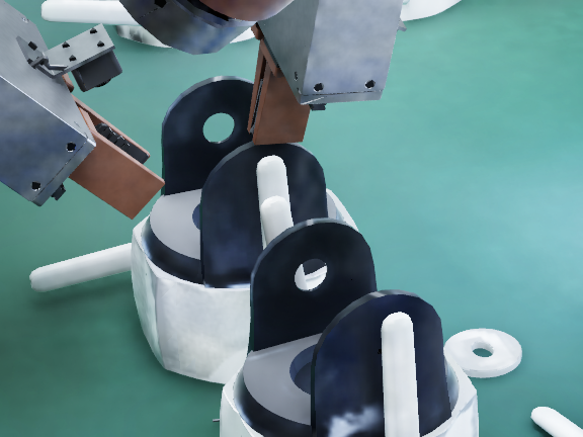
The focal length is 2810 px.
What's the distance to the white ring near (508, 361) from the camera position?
5.0 feet

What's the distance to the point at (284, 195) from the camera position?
4.8 feet

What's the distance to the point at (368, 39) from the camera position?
4.4 feet

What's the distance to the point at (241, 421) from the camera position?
4.6 feet

